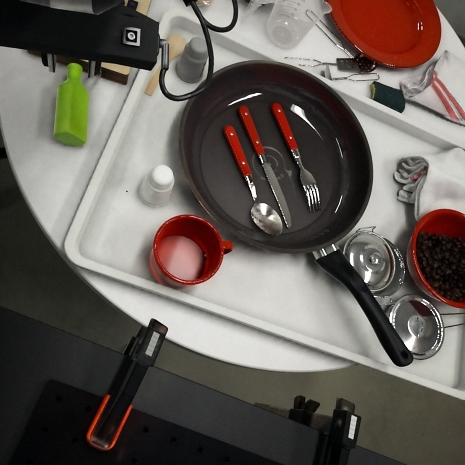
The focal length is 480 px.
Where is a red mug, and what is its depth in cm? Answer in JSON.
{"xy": [191, 249], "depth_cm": 68.7}
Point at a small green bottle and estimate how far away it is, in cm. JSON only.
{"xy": [75, 131], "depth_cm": 65.5}
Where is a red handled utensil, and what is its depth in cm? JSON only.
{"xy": [264, 218], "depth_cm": 73.0}
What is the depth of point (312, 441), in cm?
45.9
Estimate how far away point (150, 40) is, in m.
0.403
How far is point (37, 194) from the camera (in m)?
0.650
